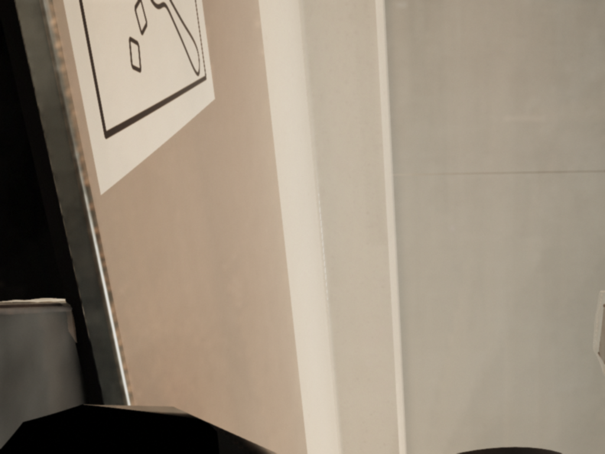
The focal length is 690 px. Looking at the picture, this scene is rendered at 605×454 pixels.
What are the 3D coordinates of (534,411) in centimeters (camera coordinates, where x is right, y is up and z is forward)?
(17.6, -14.0, 52.6)

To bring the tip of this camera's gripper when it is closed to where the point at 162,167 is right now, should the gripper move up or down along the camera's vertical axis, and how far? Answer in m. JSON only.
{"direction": "up", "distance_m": 0.030}

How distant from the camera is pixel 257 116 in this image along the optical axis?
266 mm

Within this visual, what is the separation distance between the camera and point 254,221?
238 mm

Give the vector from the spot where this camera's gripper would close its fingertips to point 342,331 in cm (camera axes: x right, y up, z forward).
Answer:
(2.0, -6.1, 39.7)

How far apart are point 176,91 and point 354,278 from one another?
376 mm

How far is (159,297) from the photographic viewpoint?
0.402 ft

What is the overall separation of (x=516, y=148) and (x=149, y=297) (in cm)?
38.6

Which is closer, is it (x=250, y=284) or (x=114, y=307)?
(x=114, y=307)

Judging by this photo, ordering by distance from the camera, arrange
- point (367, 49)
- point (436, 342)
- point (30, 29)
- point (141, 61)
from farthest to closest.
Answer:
point (436, 342)
point (367, 49)
point (141, 61)
point (30, 29)

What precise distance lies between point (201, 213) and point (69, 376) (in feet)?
0.209

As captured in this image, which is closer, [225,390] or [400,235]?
[225,390]

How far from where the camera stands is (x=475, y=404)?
53.7cm

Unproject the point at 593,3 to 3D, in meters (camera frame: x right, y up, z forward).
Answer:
(0.175, 0.135, 0.417)

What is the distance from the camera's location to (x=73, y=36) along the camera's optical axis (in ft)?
0.303

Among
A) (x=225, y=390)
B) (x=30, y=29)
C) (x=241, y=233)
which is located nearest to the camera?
(x=30, y=29)

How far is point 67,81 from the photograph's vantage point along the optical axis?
3.55 inches

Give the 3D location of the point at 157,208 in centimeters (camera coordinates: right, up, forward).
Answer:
(-2.6, 0.3, 12.5)

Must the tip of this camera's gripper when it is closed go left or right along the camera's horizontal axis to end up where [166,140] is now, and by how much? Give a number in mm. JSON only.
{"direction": "left", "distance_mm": 37}

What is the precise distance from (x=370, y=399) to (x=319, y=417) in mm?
59

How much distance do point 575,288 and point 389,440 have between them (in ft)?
0.616

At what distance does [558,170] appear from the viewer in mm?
458

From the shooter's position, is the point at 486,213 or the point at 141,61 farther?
the point at 486,213

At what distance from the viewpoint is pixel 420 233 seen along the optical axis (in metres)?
0.497

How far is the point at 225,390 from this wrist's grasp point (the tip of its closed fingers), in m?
0.056

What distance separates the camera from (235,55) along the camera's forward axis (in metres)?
0.222

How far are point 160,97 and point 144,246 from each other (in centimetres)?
3.2
